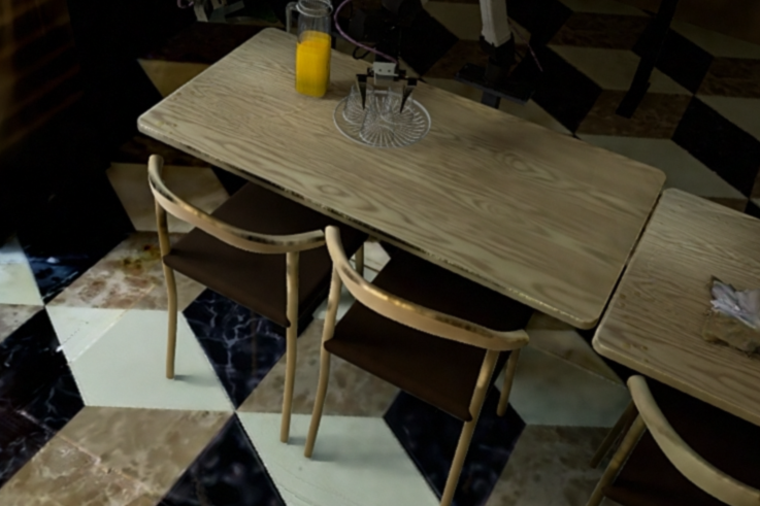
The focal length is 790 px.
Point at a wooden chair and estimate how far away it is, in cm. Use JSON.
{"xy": [421, 325], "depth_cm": 155.6}
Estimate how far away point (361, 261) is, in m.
2.170
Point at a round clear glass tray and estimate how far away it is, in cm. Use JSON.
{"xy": [401, 135], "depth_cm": 197.1}
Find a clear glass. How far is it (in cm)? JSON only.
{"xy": [377, 123], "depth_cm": 189.9}
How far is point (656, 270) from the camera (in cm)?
171.1
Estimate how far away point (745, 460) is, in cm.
169.8
